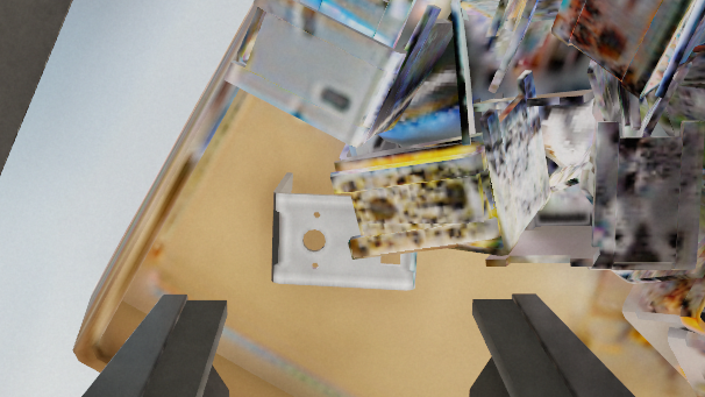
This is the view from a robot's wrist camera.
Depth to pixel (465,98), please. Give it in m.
0.181m.
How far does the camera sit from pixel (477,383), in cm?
17.2cm.
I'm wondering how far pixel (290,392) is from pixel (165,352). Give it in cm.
11.1cm.
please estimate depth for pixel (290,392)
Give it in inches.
9.8in.
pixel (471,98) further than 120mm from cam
Yes.
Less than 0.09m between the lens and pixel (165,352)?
No.
